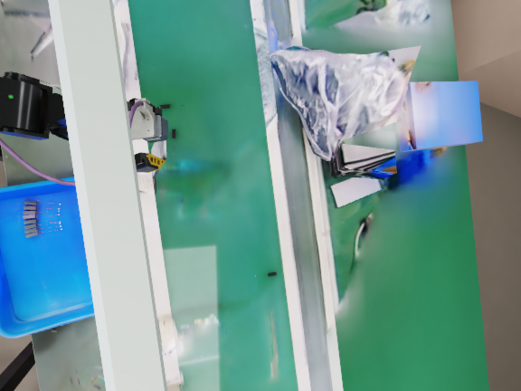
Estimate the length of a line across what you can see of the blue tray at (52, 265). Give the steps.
True span ~ 36.3 cm
Edges: (19, 184), (42, 331)
Apparent span = sqrt((42 - 19)**2 + (331 - 184)**2) = 149 px
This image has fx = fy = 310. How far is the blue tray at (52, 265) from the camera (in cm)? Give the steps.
Depth = focal length * true span / apparent span = 310 * 36.3 / 149 = 75.5 cm
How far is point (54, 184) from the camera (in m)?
0.777
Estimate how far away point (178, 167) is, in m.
0.916
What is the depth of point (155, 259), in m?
0.887
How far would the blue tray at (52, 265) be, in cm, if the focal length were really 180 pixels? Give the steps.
Depth = focal length * true span / apparent span = 180 * 36.3 / 149 = 43.9 cm
